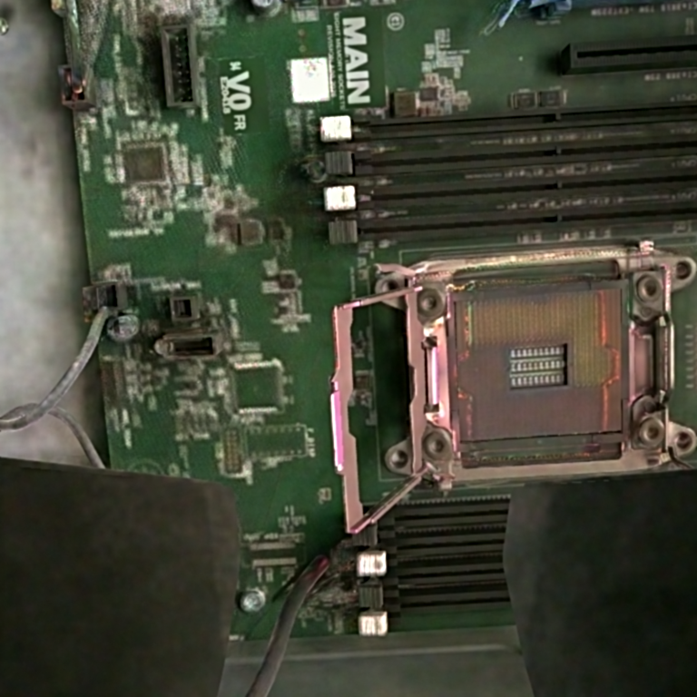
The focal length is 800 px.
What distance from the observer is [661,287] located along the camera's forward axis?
0.254 m

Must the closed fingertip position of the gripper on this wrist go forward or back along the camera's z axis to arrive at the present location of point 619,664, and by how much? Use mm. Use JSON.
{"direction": "back", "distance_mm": 35}

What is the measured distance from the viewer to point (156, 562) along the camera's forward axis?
5.7 cm

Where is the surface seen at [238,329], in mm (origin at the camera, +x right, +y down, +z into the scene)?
(-36, -6, 263)

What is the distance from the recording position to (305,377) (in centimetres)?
26.5

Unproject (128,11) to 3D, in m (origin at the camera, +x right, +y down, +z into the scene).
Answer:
(-0.068, -0.104, 0.249)

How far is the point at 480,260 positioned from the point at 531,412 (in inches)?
2.08

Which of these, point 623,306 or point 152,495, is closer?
point 152,495

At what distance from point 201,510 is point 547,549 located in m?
0.032

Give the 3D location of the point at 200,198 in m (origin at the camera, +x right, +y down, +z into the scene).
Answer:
(-0.047, -0.048, 0.257)

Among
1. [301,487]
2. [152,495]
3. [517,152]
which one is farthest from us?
[301,487]

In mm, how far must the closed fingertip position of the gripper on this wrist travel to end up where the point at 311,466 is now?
178

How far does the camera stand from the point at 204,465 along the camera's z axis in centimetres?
26.9

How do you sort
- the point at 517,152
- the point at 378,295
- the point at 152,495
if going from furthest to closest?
1. the point at 517,152
2. the point at 378,295
3. the point at 152,495

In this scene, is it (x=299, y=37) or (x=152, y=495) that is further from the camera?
(x=299, y=37)

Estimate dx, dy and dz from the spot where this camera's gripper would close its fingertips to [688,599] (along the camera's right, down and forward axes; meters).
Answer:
(0.017, -0.005, -0.046)

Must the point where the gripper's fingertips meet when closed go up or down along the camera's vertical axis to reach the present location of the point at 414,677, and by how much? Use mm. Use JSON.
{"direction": "down", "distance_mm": 85}

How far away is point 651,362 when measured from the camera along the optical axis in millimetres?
262

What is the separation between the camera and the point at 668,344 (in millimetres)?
254

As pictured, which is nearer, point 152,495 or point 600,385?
point 152,495

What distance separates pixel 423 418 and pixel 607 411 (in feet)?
0.201

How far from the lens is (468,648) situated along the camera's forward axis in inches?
10.61

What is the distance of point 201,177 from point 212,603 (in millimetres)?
199

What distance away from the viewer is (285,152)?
255mm

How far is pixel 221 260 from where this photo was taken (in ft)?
0.852

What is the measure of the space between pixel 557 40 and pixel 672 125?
45mm

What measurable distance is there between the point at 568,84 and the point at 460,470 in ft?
0.420
